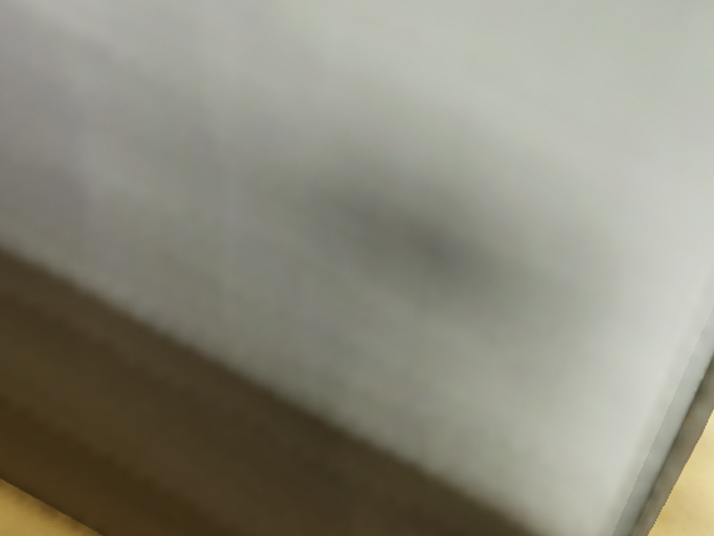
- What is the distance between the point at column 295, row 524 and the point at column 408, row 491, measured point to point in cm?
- About 4 cm
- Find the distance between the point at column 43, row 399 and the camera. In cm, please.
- About 39 cm
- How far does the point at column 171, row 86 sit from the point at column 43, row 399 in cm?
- About 11 cm
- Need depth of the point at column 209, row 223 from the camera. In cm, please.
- About 31 cm
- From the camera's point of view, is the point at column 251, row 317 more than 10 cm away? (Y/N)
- Y
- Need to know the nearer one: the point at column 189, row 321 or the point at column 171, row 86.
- The point at column 171, row 86
